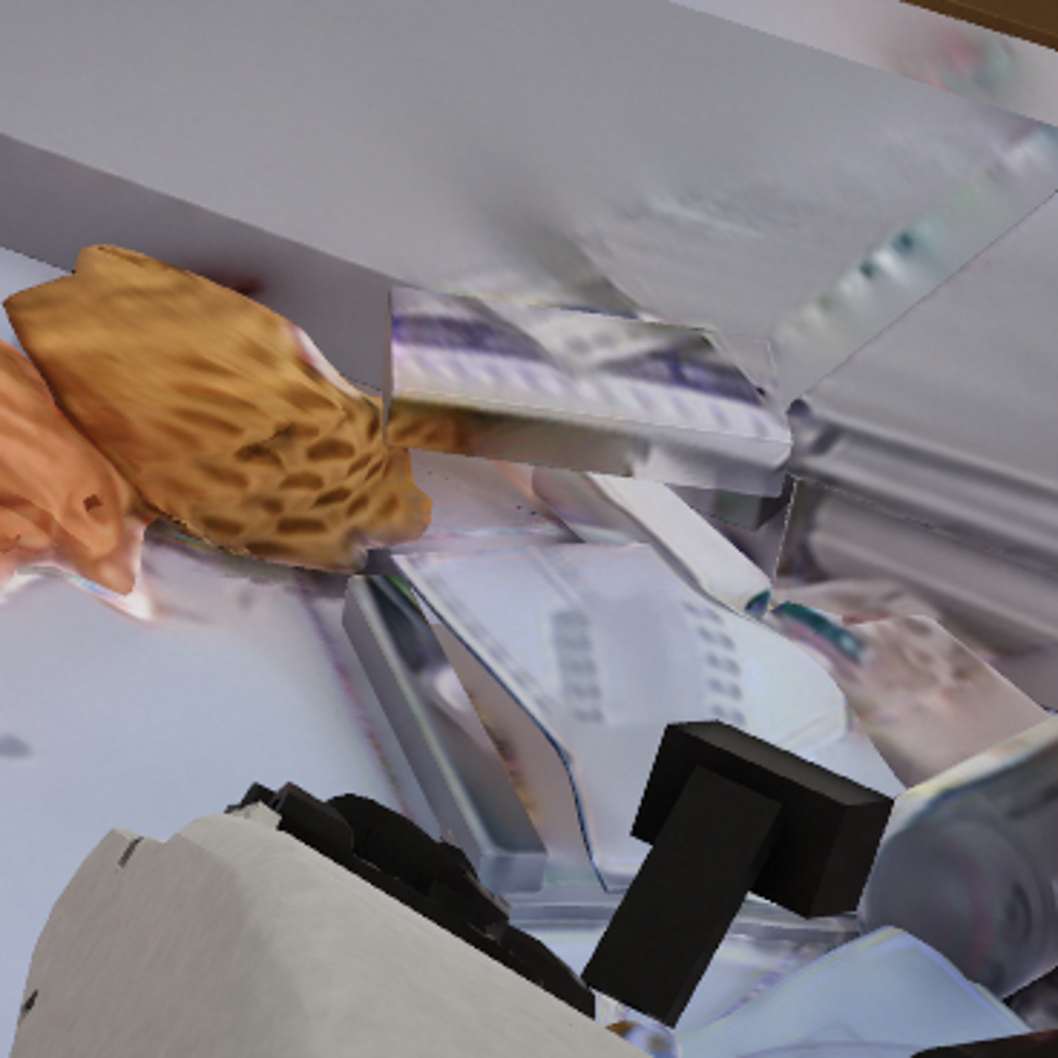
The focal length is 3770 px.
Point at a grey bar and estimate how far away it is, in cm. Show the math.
Location: (441, 771)
Endpoints: (405, 754), (476, 716)
Size in the image = √((476 - 405)² + (754 - 716)²) = 81 px
True size ≈ 2.7 cm
Depth = focal length · true size / size in the image = 3770 · 2.7 / 81 = 125.7 cm
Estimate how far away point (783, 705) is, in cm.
127.3
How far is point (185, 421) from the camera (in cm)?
135.0
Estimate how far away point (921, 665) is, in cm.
132.2
